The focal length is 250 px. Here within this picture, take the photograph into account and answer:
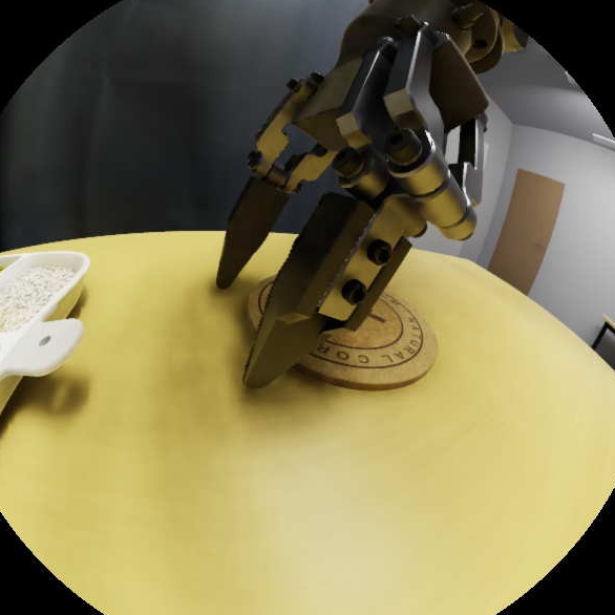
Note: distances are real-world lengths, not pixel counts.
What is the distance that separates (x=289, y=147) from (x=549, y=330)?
72.5 centimetres

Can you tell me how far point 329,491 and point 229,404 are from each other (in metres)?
0.038

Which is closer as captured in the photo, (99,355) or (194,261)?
(99,355)

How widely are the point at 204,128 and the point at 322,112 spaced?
0.592 m

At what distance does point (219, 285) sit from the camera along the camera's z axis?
126 millimetres

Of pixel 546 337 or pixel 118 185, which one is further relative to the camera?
pixel 118 185

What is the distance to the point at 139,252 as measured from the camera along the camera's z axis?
155mm

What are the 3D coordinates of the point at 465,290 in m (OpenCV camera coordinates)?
(0.163, -0.019, 0.221)

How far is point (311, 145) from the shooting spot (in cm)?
66.4

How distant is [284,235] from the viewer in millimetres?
249

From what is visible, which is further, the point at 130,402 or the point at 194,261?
the point at 194,261

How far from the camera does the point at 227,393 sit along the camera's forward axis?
72mm

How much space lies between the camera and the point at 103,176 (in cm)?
37.4

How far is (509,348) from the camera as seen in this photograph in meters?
0.132

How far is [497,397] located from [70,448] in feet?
0.539

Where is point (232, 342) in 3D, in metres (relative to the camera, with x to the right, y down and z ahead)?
(-0.029, 0.014, 0.093)

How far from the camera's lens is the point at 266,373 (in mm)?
70
